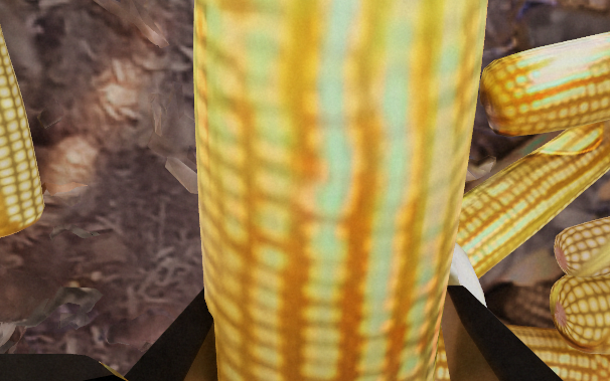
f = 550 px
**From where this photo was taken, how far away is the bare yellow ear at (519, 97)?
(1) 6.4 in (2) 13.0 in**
2

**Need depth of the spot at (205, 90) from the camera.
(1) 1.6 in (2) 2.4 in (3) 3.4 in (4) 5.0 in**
3

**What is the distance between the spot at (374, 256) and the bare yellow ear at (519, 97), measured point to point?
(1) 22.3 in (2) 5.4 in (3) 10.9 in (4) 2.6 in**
3

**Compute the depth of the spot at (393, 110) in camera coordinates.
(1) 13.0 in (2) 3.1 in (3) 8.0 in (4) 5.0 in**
2

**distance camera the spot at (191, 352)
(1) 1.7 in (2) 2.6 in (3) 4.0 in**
3

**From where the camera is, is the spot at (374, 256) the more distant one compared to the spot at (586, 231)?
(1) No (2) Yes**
1

